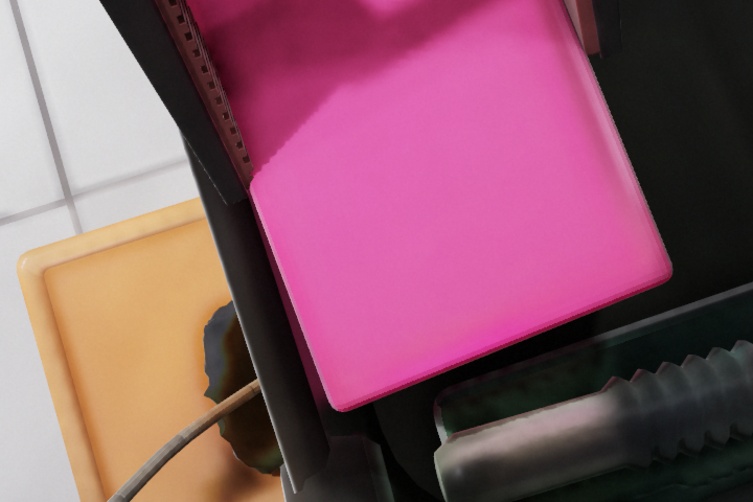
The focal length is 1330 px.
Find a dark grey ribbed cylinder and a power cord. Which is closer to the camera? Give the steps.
Dark grey ribbed cylinder: at (674, 381), depth ≈ 29.3 cm
Power cord: at (201, 427), depth ≈ 51.4 cm
Depths: 29.3 < 51.4
Closer: dark grey ribbed cylinder
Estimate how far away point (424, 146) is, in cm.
26.4
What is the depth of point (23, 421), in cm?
91.8
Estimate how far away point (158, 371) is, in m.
0.640
